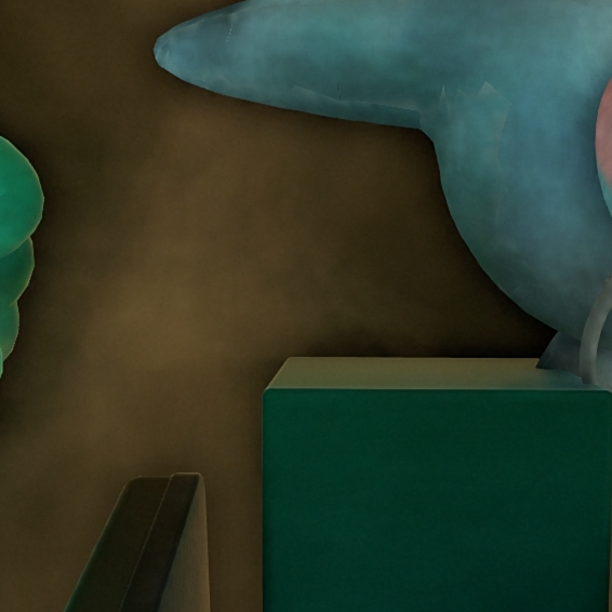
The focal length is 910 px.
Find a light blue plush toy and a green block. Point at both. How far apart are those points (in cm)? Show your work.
Light blue plush toy: at (546, 76), depth ≈ 7.3 cm
Green block: at (483, 505), depth ≈ 7.5 cm
Difference across the image ≈ 3.5 cm
Depth difference = 7.5 - 7.3 = 0.2 cm
Total distance = sqrt(difference across the image^2 + depth difference^2) = sqrt(3.5^2 + 0.2^2) = 3.5 cm
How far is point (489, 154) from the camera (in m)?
0.077
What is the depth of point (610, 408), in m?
0.074
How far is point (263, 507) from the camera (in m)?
0.075
